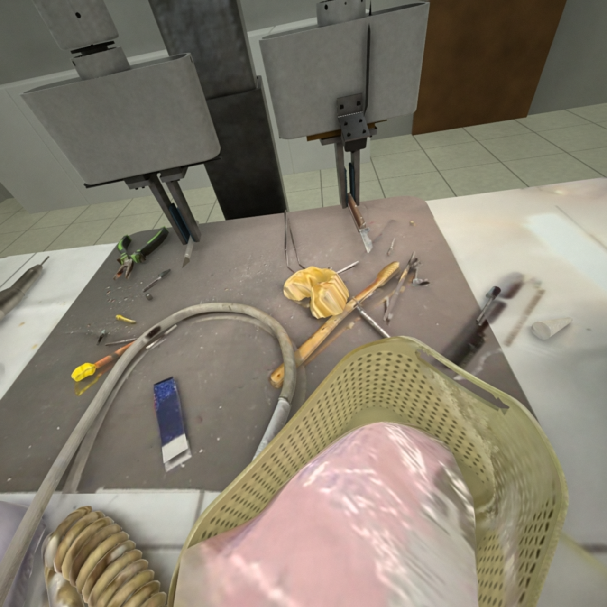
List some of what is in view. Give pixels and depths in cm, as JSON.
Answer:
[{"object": "gray hose", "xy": [26, 534], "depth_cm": 18.4}, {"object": "yellow handled brush", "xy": [324, 331], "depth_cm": 28.1}, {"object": "beige coiled cord", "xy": [96, 560], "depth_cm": 17.3}]

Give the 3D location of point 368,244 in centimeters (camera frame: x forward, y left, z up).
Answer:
(33.9, -7.4, 6.7)

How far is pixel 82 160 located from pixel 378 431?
384 millimetres

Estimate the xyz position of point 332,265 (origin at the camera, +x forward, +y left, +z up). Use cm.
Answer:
(36.1, -3.6, 4.7)

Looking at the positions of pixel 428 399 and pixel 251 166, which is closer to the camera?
pixel 428 399

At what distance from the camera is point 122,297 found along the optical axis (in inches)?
15.05

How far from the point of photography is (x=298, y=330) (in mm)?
300

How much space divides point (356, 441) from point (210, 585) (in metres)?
0.092

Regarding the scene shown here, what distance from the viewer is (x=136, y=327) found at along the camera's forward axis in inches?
13.34

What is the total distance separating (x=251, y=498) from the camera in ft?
0.532

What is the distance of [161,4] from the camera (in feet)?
1.357

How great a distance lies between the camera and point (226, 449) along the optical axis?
0.230m

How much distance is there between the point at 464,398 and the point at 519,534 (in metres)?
0.061

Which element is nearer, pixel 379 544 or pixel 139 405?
pixel 379 544

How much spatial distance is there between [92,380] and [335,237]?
1.059 ft

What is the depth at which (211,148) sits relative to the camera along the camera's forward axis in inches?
12.71

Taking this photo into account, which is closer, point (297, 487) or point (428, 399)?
point (297, 487)

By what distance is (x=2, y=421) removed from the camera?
0.917 feet
